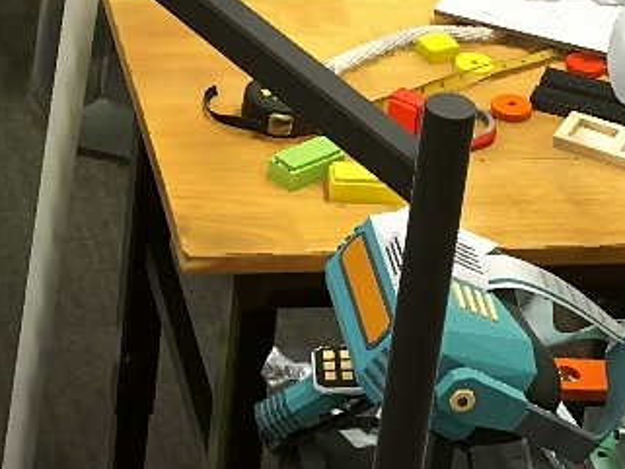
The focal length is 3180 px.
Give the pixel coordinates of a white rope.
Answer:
[361, 57]

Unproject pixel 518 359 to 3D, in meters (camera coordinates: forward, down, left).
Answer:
(2.273, 0.089, -0.148)

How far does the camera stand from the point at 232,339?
2.789 meters

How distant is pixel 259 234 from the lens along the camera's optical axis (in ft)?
8.913

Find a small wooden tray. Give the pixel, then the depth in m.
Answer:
(594,137), 2.906 m

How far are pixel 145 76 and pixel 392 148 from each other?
1.015m

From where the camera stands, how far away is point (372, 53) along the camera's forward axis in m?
2.981

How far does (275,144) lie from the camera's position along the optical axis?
2844 millimetres

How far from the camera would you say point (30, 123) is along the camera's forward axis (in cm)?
450.8

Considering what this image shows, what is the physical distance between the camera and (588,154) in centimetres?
287.7

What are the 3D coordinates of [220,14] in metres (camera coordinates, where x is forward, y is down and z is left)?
(2.052, -0.142, 0.059)

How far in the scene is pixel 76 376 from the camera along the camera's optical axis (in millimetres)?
4004

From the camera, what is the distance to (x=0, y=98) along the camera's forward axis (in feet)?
14.955

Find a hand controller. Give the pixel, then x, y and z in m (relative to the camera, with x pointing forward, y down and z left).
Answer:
(328, 360), at (2.455, 0.098, -0.012)

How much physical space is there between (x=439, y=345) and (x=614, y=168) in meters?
0.927
